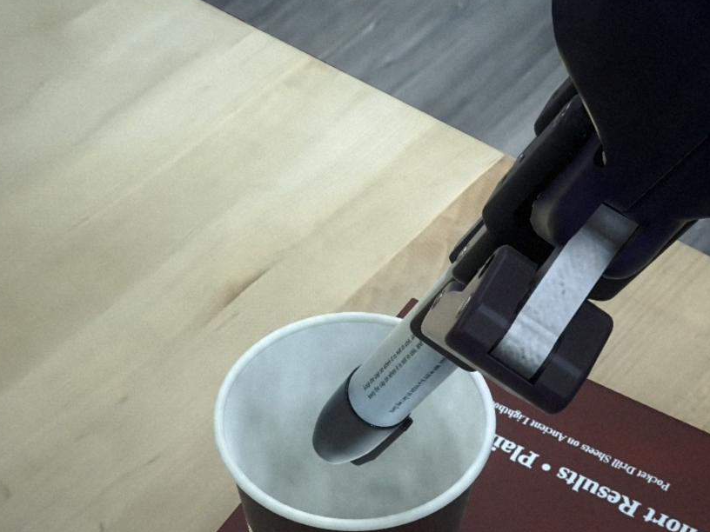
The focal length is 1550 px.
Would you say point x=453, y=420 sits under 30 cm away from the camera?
No.
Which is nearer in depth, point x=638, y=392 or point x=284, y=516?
Point x=284, y=516.
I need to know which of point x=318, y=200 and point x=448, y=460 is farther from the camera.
Point x=318, y=200.
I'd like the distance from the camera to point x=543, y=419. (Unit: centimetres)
Roughly 63.2 cm.
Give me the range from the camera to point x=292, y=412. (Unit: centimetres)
Roughly 54.4 cm.
